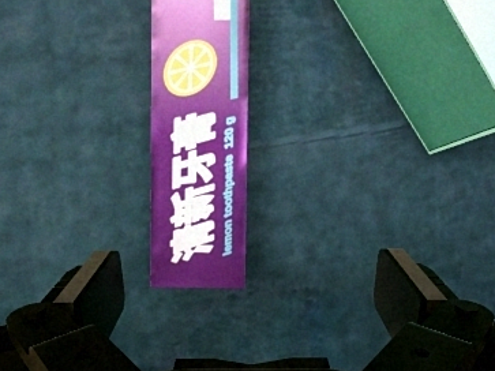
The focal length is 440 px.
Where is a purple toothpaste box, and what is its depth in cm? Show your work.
Position in the image: (182, 127)
Edge pixels: (151, 129), (248, 130)
Apparent size = √((248 - 151)² + (130 - 129)²) = 97 px
Actual size ≈ 5.6 cm
Depth = focal length × actual size / apparent size = 440 × 5.6 / 97 = 25.4 cm
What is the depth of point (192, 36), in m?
0.259
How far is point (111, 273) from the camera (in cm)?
13.7
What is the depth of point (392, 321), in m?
0.134
